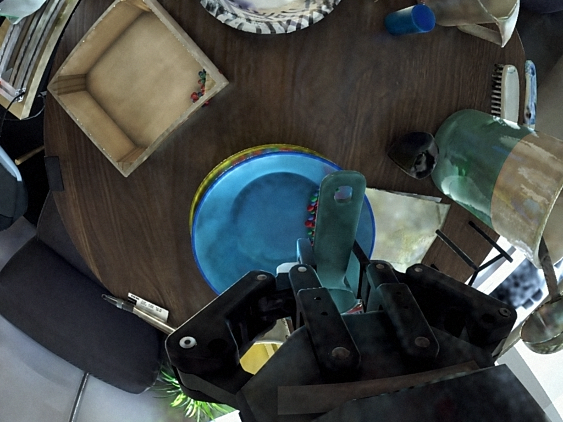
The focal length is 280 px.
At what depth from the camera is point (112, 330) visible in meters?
1.05

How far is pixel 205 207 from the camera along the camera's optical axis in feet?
0.81

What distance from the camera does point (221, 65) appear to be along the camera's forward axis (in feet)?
0.85

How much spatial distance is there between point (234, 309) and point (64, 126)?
0.33 meters

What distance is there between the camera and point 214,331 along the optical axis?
84 mm

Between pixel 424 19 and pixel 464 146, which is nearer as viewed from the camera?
pixel 424 19

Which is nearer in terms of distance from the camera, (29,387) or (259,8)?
(259,8)

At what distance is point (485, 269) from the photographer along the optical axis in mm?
764

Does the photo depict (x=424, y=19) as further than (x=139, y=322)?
No

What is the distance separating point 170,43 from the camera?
0.780ft

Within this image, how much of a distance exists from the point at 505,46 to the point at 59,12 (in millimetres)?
833

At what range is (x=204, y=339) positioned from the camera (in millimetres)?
80

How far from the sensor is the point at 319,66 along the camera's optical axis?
0.27m

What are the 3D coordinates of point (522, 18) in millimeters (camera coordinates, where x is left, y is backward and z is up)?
(-989, -637, 789)

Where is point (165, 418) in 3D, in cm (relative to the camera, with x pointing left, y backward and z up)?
(62.0, -111.4, -111.5)

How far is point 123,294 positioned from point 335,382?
0.43 meters

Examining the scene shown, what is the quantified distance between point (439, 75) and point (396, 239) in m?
0.23

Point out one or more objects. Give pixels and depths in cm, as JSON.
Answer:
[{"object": "wooden box", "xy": [138, 109], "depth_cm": 26.5}, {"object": "ladle", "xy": [156, 314], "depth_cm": 40.6}, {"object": "blue cylinder block", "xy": [417, 21], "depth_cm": 20.1}, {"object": "dish brush", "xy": [508, 114], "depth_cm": 28.7}]
